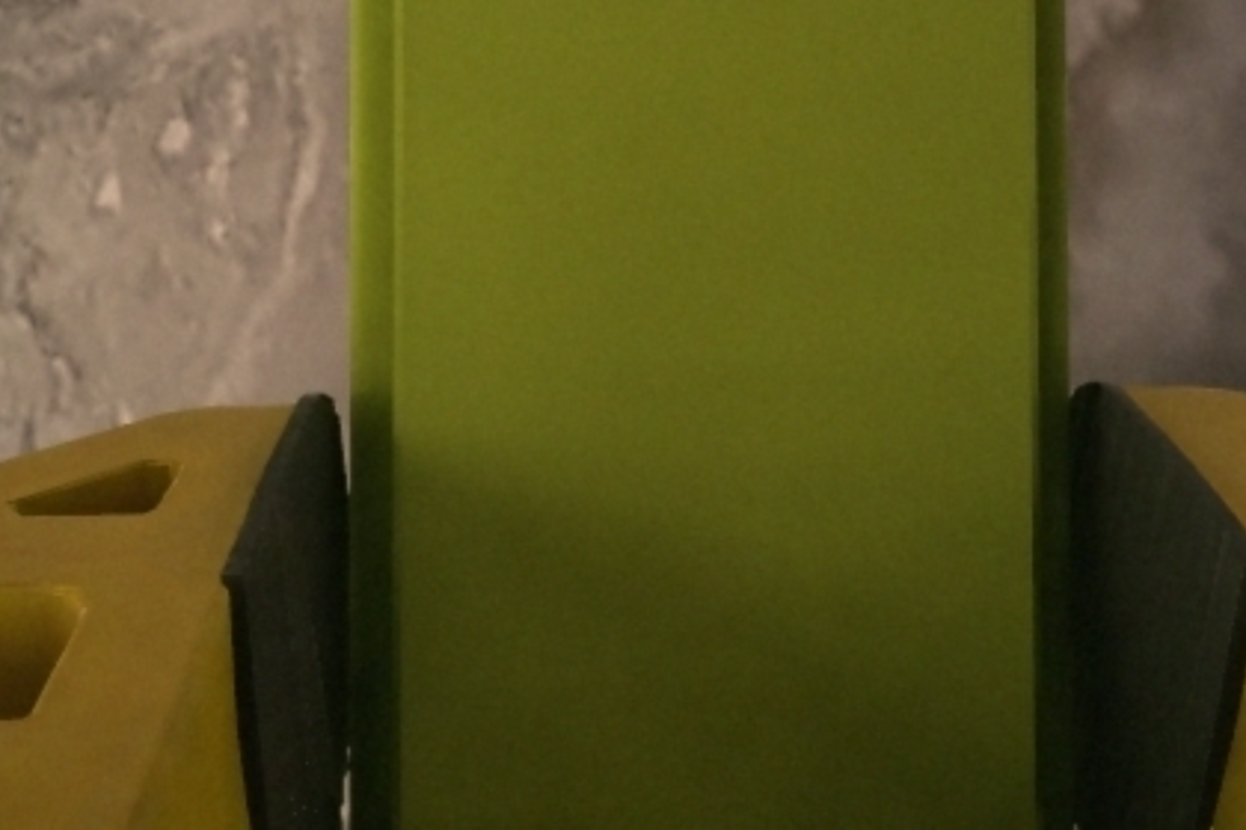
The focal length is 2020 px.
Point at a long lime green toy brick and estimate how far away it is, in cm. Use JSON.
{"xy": [846, 45], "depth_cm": 8.3}
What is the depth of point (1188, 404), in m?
0.084
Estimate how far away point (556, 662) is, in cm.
8.3
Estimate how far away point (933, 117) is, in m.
0.083
